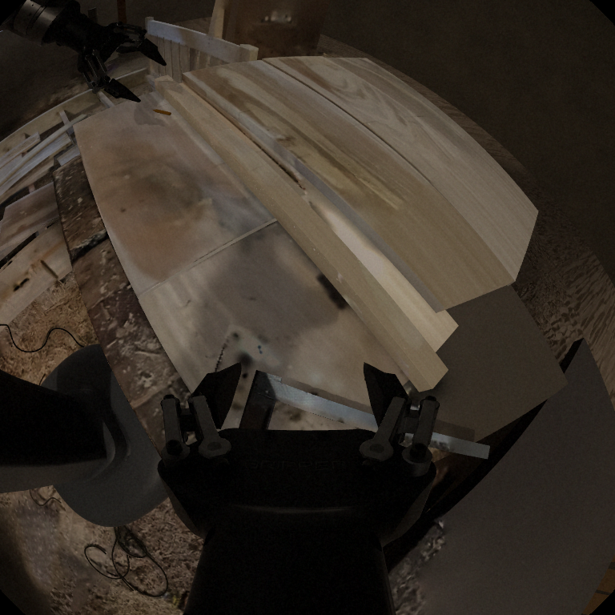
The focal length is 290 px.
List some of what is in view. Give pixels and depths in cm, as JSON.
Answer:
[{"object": "long narrow pale wooden strip", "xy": [361, 301], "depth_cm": 32.6}, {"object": "try square", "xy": [256, 404], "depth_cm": 27.0}, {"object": "pale board", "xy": [357, 88], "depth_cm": 59.6}]

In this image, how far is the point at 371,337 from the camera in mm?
342

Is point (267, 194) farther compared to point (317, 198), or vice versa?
point (317, 198)

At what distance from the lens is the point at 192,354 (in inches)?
11.45

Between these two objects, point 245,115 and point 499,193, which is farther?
point 499,193

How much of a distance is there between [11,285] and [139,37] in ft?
3.69

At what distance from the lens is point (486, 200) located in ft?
1.66

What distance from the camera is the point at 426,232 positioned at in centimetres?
41.0

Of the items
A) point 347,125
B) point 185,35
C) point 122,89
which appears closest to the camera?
point 122,89

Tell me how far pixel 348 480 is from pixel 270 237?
33.1cm

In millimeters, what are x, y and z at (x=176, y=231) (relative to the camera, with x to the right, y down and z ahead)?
(-173, -101, 343)

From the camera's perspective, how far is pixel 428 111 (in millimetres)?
637

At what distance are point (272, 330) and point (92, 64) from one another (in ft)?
1.40

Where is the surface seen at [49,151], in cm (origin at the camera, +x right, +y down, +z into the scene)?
(-134.5, -81.1, 90.4)

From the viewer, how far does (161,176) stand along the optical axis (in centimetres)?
37.5

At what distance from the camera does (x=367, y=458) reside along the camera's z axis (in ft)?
0.26

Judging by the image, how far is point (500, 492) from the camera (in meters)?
0.36

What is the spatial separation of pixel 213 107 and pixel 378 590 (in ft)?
2.20
